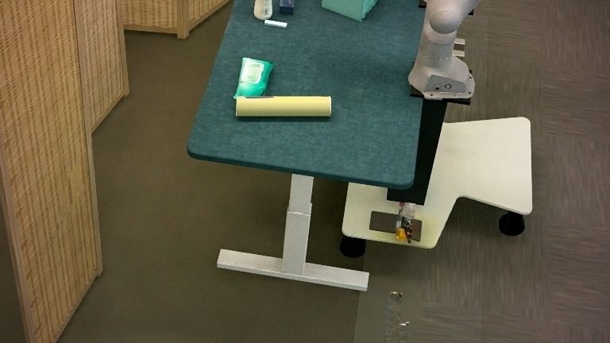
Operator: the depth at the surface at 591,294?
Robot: 3.92 m
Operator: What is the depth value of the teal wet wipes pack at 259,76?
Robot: 3.42 m
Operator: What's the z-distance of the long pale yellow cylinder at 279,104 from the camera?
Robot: 3.33 m
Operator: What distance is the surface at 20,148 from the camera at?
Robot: 2.90 m
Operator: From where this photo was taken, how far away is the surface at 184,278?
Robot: 3.83 m
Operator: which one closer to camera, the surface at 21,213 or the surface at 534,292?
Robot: The surface at 21,213
